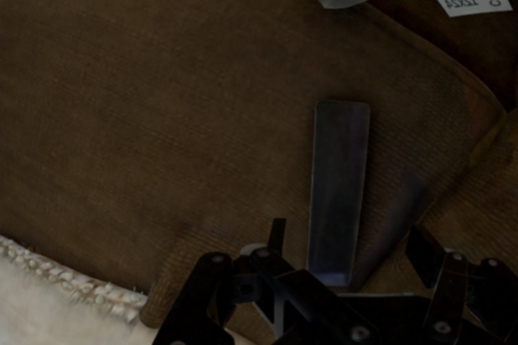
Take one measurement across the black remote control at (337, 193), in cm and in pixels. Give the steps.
Real size ≈ 3.7 cm
Endpoints: (311, 191), (361, 195)
Size in pixels = √((361 − 311)² + (195 − 191)²) = 50 px
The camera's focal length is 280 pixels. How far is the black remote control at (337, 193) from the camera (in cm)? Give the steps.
Distance = focal length × real size ÷ size in pixels = 280 × 3.7 ÷ 50 = 20.7 cm
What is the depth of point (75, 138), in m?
0.209
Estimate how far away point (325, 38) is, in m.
0.176
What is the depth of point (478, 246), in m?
0.154
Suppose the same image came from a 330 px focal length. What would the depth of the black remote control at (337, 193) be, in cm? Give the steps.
Distance = focal length × real size ÷ size in pixels = 330 × 3.7 ÷ 50 = 24.4 cm
